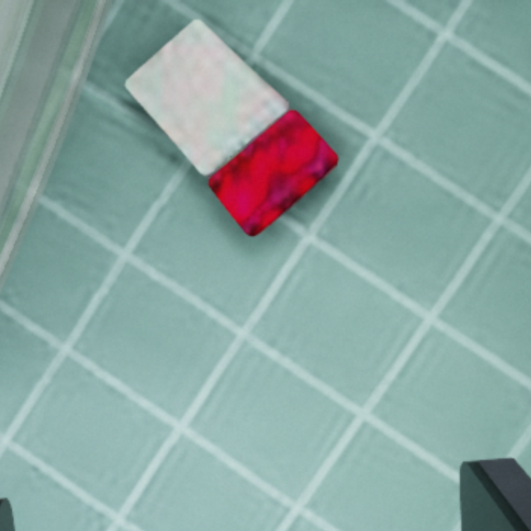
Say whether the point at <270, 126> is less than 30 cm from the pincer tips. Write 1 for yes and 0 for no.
1
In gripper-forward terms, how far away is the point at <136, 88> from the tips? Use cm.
19.7
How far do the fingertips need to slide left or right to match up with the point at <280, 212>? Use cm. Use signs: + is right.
1.9
